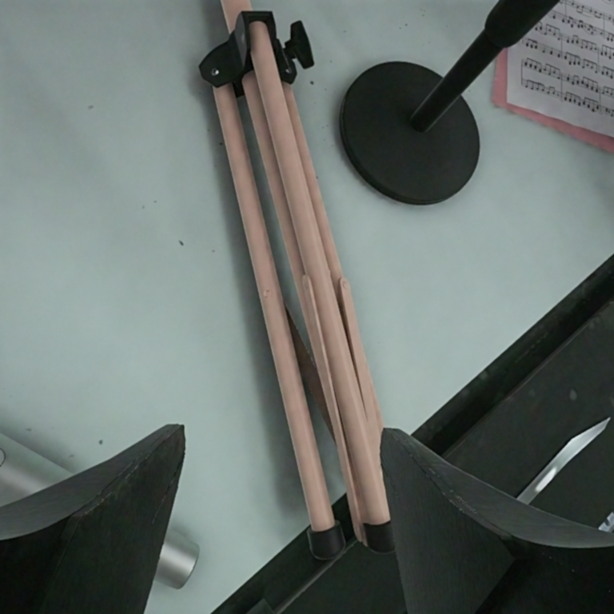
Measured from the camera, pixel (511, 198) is 14.4 in away.
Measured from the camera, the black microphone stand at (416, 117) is 12.7 in away.
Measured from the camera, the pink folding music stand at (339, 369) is 9.5 in away.
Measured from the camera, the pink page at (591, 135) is 15.8 in away.
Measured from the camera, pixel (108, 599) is 3.5 in away.
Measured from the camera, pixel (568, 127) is 15.6 in away.
